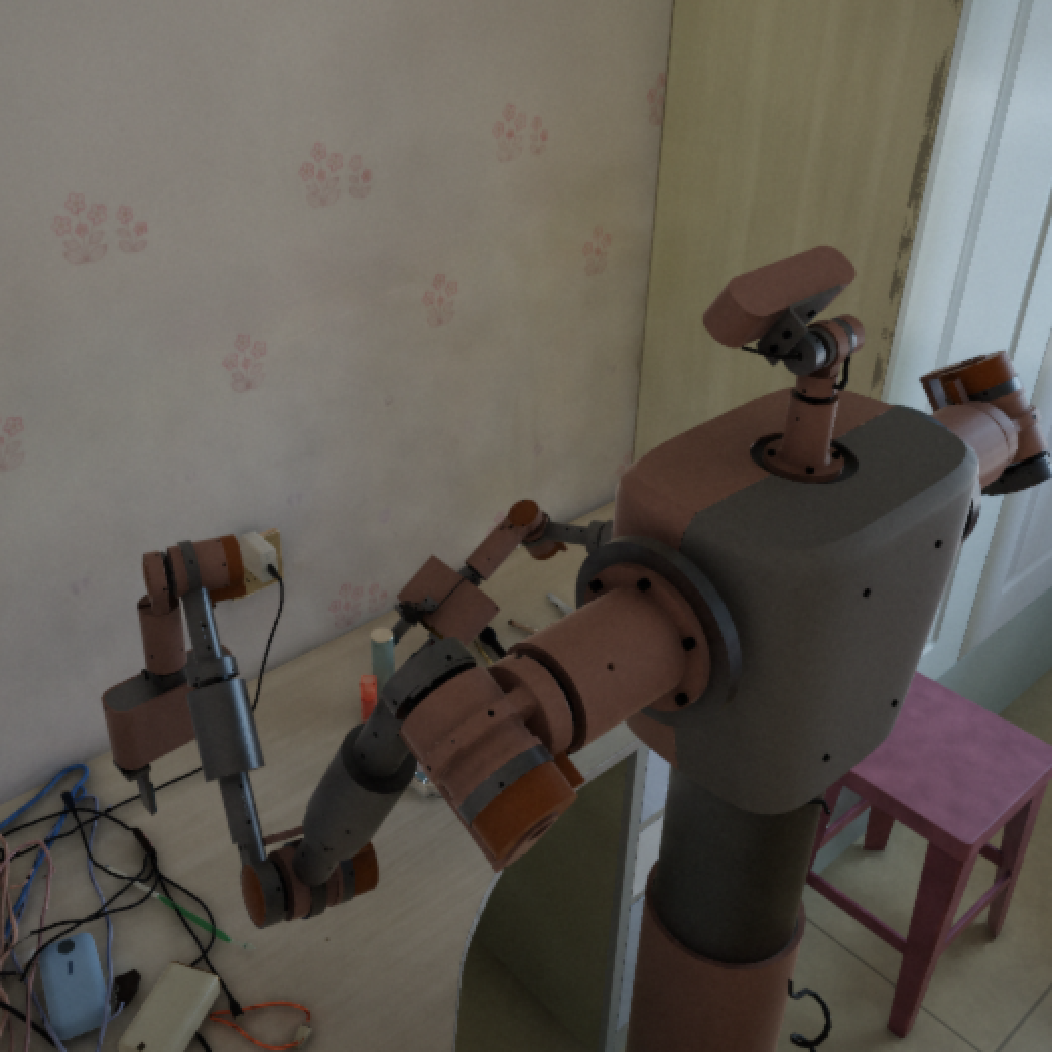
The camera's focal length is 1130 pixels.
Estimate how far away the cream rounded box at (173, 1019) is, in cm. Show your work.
True size ≈ 6.2 cm
Endpoints: (145, 1002), (195, 1032)
Size in pixels = √((195 - 145)² + (1032 - 1002)²) = 58 px
Depth = focal length × true size / size in pixels = 1130 × 6.2 / 58 = 120.8 cm
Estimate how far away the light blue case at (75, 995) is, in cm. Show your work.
True size ≈ 10.5 cm
Endpoints: (65, 939), (83, 1031)
Size in pixels = √((83 - 65)² + (1031 - 939)²) = 94 px
Depth = focal length × true size / size in pixels = 1130 × 10.5 / 94 = 126.2 cm
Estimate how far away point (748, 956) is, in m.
1.210
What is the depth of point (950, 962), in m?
2.130
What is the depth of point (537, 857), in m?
1.913
